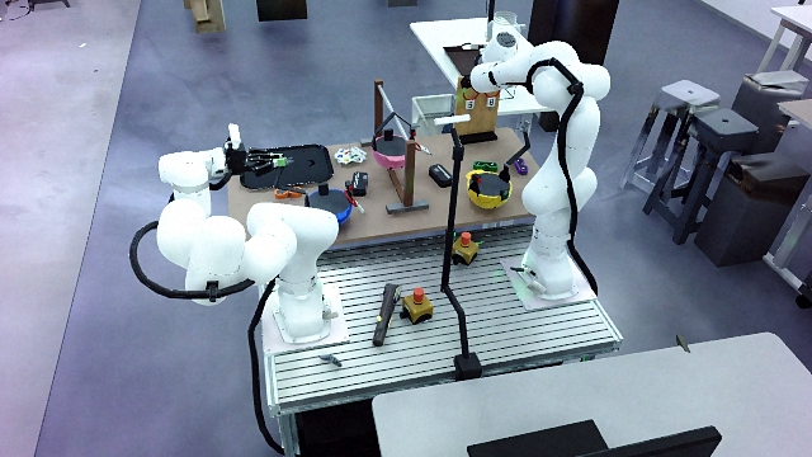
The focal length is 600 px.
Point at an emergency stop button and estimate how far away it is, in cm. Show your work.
Location: (421, 311)
Edges: (399, 317), (428, 299)
Size in the image = √((428 - 399)² + (317 - 299)²) = 34 px
True size ≈ 10.6 cm
Distance from the camera = focal length × true size / size in the image = 600 × 10.6 / 34 = 187.1 cm
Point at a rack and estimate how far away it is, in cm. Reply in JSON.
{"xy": [409, 182], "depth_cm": 202.4}
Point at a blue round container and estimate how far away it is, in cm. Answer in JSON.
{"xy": [327, 197], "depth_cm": 207.0}
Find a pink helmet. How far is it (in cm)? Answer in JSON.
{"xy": [382, 147], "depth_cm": 224.7}
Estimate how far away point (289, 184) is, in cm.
218.8
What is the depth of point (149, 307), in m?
2.891
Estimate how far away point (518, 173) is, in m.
2.318
